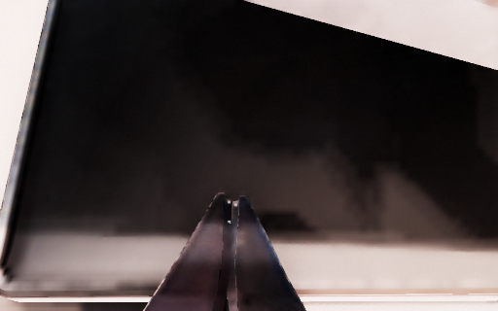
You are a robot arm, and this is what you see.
Is pixel (369, 212) leftward or rightward of the gripper? Reply in plain English.

Should be right.

Compute the lateral displacement of pixel (86, 164) from the center of the fingertips. Round it. Reply in plain English.

Just about 3 cm to the left.

For pixel (476, 210), what's the left/right correction for the gripper? Round it. Reply in plain English.

Approximately 5 cm to the right.

